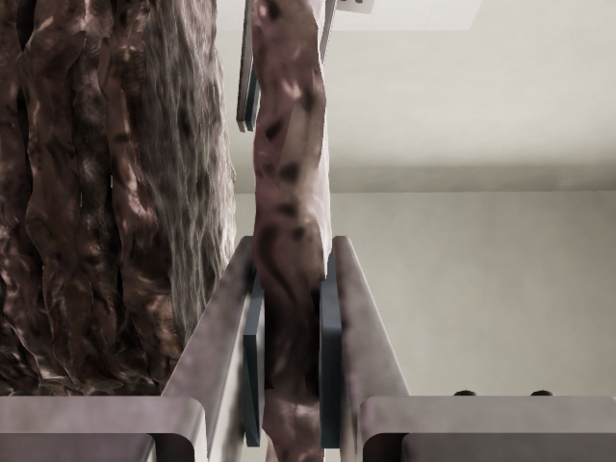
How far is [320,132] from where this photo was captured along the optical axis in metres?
0.115

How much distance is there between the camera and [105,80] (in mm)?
164

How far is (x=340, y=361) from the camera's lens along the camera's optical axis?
0.095m

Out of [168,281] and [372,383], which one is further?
[168,281]

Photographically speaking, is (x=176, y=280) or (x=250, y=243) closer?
(x=250, y=243)

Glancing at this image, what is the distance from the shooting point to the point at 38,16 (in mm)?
171

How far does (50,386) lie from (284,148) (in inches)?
6.33

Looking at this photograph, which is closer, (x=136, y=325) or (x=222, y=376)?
(x=222, y=376)

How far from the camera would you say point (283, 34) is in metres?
0.116

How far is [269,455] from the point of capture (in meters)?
0.140

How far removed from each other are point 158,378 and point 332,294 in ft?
0.349

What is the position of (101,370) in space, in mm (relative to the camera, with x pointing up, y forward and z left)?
(-41, 184, 61)

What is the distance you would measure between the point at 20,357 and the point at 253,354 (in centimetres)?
14.3

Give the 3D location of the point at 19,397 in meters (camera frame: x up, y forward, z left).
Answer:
(-0.017, 0.062, 0.029)

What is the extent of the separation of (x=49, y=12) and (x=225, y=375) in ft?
0.438

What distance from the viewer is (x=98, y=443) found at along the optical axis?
0.055 metres

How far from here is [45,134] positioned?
0.160 metres

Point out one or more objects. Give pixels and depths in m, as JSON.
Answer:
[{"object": "dark seaweed disc", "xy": [72, 347], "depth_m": 0.175}]
